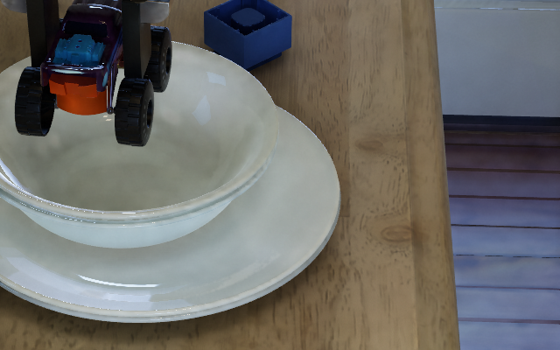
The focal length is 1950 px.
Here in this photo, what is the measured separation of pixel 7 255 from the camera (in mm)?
828

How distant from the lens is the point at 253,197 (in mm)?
877

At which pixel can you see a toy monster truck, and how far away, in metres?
(93,51), 0.762 metres

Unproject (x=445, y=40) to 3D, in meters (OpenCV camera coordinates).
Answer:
(0.205, -0.166, 2.411)

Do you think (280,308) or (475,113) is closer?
(280,308)

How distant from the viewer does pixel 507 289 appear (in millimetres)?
2249

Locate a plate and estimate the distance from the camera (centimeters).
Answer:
(79,314), 79.5 centimeters

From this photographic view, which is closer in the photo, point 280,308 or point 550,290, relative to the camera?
point 280,308

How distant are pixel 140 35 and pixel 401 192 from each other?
0.177m

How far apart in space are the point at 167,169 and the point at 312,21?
164mm

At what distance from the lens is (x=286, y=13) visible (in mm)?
968

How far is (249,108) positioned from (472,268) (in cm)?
143.1

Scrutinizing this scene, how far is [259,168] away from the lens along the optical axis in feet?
2.720

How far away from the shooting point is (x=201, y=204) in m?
0.808

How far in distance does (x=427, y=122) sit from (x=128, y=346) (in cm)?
21.4

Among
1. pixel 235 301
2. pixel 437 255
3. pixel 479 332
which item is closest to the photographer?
pixel 235 301

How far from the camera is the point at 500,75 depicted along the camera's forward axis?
96.06 inches

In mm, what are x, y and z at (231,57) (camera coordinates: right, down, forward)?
(-24, -58, 966)

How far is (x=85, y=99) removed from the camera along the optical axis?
2.531ft
